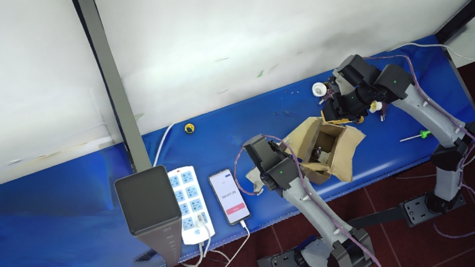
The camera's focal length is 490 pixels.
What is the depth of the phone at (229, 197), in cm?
149.7
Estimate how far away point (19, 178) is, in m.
1.45
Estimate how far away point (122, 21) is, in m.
0.85
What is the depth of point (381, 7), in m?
1.28
